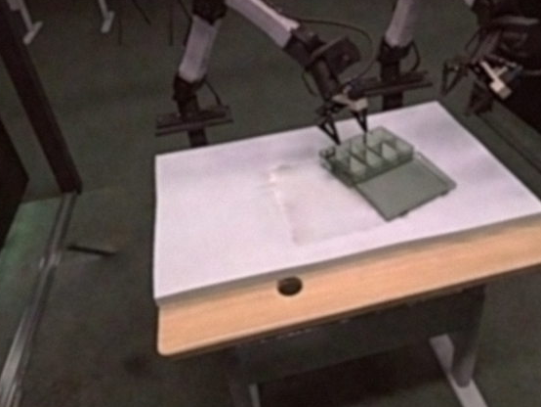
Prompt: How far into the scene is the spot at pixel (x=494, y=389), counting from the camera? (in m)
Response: 1.38 metres

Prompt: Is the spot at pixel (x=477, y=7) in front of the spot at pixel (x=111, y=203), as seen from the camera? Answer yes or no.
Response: Yes

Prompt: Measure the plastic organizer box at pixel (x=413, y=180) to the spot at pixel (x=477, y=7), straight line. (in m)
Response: 0.41 metres

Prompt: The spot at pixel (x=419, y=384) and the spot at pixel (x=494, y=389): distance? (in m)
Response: 0.20 metres

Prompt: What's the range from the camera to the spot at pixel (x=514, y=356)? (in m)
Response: 1.44 metres

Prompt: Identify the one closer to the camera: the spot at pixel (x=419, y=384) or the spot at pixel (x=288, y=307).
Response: The spot at pixel (x=288, y=307)

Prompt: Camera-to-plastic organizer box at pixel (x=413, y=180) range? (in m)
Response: 1.09 metres

